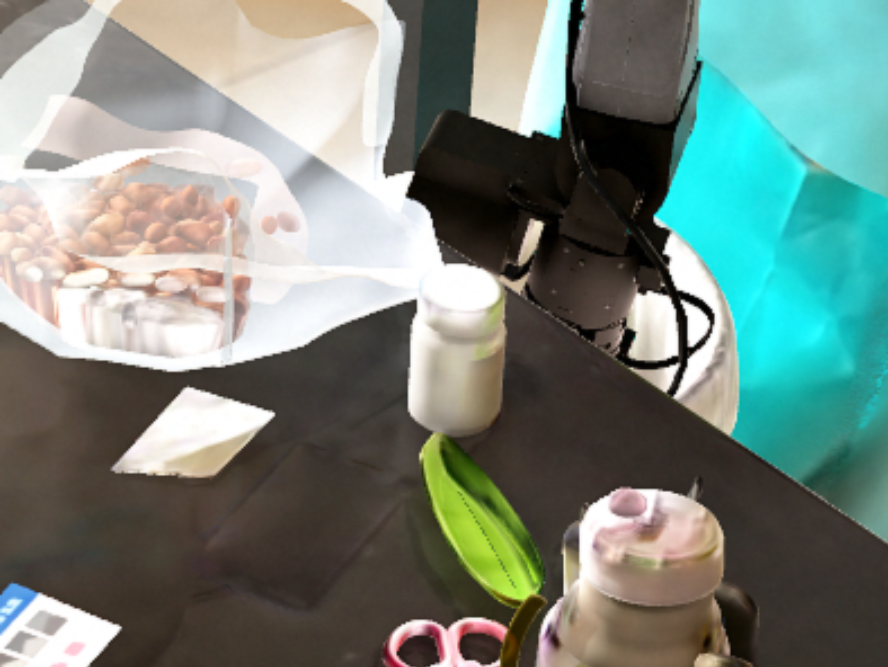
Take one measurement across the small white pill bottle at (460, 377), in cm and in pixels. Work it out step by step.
Actual size ≈ 4.1 cm
Opposite edges: (410, 374), (502, 380)
Size in the image = sqrt((502 - 410)^2 + (380 - 374)^2) = 92 px
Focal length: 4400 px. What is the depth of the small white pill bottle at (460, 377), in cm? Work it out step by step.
Distance = focal length * actual size / size in the image = 4400 * 4.1 / 92 = 196.1 cm
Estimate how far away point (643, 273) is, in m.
2.238
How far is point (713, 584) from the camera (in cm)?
158.4
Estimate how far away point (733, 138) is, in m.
2.398
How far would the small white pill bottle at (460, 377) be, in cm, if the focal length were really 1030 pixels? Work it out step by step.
Distance = focal length * actual size / size in the image = 1030 * 4.1 / 92 = 45.9 cm
